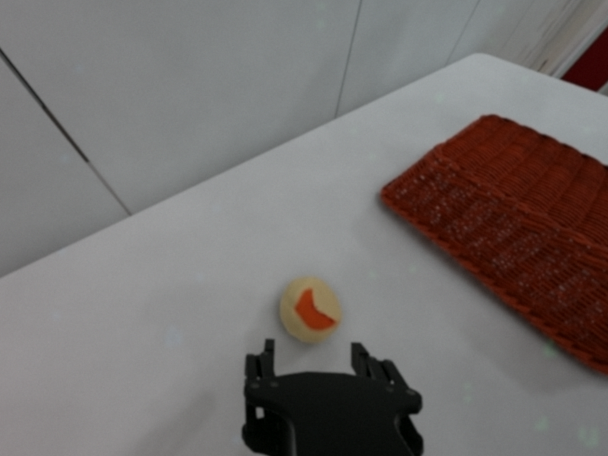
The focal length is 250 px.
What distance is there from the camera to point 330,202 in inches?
14.19

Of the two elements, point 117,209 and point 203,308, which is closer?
point 203,308

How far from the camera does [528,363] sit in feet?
0.918

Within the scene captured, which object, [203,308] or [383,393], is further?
[203,308]

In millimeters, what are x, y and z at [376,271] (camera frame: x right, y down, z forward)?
(80, 48, 312)

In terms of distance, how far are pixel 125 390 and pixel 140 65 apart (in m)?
0.300

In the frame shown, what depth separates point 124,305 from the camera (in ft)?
0.831

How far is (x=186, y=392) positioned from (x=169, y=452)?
1.54 inches

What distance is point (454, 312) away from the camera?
0.976ft

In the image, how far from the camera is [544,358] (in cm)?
28.5

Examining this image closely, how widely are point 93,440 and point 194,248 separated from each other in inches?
7.21

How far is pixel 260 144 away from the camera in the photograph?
1.274 feet

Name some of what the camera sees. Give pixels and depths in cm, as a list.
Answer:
- round pastry [314, 299]: 22.9 cm
- reddish-brown basket [567, 185]: 28.8 cm

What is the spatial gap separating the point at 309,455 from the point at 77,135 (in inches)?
11.90

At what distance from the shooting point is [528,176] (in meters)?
0.288

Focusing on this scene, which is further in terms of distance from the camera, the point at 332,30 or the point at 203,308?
the point at 332,30

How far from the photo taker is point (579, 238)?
0.248m

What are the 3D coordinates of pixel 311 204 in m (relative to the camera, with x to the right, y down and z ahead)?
(0.004, -0.037, 0.355)
